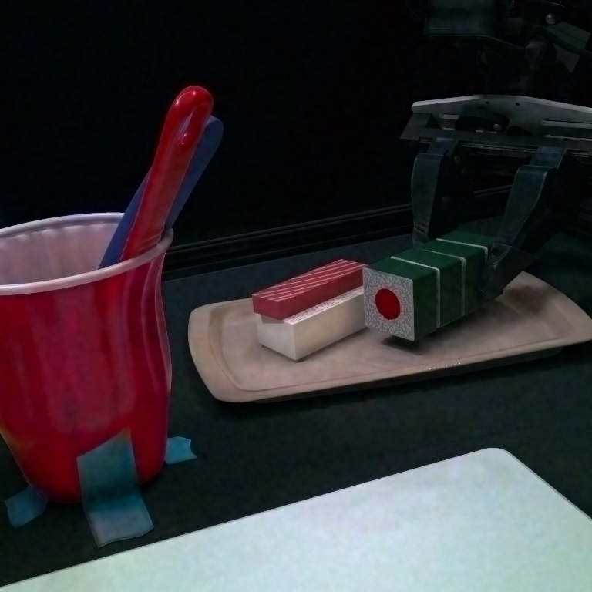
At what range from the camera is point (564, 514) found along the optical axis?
1.173 feet

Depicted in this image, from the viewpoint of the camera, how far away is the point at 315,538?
1.168ft

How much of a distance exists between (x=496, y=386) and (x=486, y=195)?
1.071 ft

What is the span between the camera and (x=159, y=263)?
0.39m

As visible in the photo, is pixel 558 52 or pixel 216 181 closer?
pixel 558 52

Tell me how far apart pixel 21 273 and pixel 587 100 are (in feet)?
1.85

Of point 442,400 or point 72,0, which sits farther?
point 72,0

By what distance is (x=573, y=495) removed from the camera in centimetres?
38.1

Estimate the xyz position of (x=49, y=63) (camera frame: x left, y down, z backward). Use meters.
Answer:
(0.170, -0.161, -0.634)

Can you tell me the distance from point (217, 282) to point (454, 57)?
271 millimetres

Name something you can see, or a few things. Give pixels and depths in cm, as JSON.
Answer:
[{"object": "toy salmon slice", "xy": [348, 276], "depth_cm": 54.8}, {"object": "sushi slice", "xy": [414, 312], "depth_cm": 50.0}, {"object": "red utensil", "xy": [147, 228], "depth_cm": 35.6}, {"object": "red cup", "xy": [103, 403], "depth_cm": 37.6}]

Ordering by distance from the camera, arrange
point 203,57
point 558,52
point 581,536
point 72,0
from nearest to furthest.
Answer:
point 581,536, point 558,52, point 72,0, point 203,57

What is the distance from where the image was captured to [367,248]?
2.369ft

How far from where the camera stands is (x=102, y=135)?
2.169 ft

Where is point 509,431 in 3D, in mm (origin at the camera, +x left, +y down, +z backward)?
(-102, 64, -435)

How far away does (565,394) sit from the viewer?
465mm

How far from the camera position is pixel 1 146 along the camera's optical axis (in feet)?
2.09

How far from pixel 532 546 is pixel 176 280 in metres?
0.40
